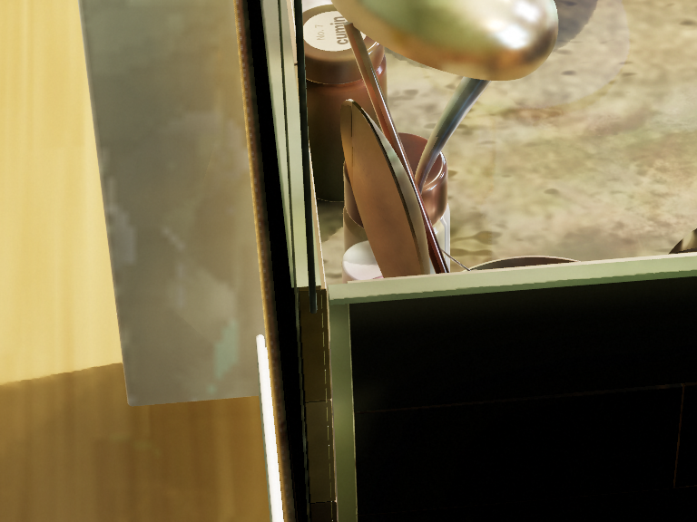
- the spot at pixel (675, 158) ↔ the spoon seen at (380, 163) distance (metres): 0.44
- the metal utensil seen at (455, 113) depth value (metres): 0.91
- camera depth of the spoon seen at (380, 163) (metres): 0.84
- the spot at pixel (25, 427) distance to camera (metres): 2.39
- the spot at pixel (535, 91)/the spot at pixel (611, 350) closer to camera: spot at pixel (611, 350)
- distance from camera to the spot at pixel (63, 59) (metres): 2.81
